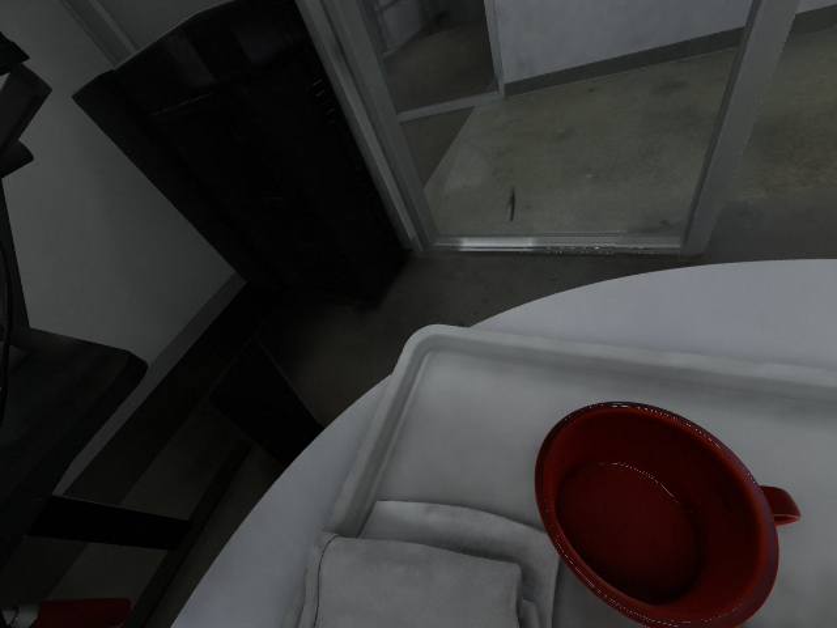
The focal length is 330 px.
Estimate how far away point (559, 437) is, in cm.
17.9
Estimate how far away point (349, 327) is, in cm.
151.3
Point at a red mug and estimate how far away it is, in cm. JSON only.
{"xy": [653, 540], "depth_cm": 19.8}
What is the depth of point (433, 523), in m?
0.239
